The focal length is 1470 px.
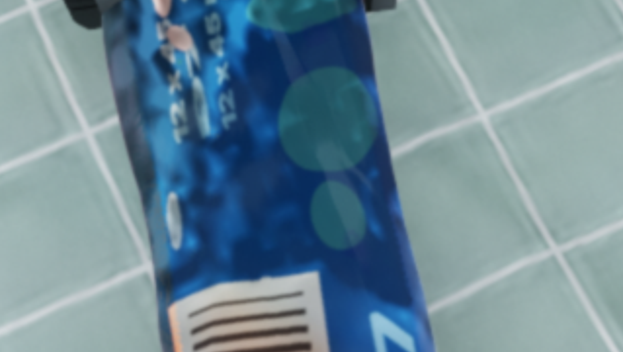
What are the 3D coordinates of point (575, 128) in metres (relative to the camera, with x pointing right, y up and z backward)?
(0.067, 0.012, -0.371)

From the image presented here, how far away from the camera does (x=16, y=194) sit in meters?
0.368

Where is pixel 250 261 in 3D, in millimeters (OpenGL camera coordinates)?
(-11, -15, -265)

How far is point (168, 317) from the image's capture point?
26.6 cm

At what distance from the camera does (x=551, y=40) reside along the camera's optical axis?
37.8cm

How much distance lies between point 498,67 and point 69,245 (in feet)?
0.385

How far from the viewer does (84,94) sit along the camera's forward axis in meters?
0.377

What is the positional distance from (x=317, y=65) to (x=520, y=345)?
0.366 feet

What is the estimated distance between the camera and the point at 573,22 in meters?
0.380

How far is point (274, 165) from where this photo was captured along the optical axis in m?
0.269

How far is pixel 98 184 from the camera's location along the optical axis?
369 millimetres

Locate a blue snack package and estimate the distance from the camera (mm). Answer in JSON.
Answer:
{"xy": [286, 114], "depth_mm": 271}

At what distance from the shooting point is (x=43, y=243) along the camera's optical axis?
1.194 feet
